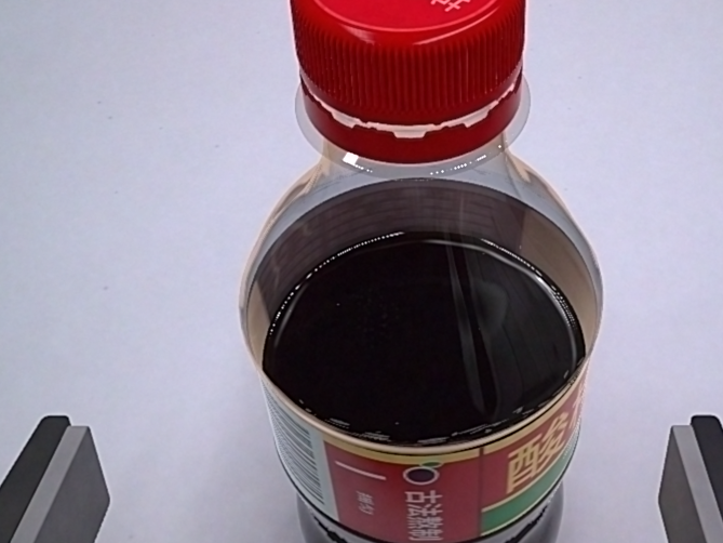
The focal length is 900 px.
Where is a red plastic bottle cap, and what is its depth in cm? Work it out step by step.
Location: (380, 14)
Edges: (291, 23), (524, 23)
Size in pixels = 524 − 291 = 233 px
Physical size ≈ 2.8 cm
Depth = focal length × physical size ÷ size in pixels = 900 × 2.8 ÷ 233 = 10.8 cm
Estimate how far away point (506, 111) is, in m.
0.117
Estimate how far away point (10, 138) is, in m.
0.337
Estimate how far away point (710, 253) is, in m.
0.295
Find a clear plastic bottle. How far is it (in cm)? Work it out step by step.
Location: (432, 475)
Edges: (253, 362), (594, 345)
Size in pixels = √((594 − 253)² + (362 − 345)²) = 341 px
Physical size ≈ 5.4 cm
Depth = focal length × physical size ÷ size in pixels = 900 × 5.4 ÷ 341 = 14.3 cm
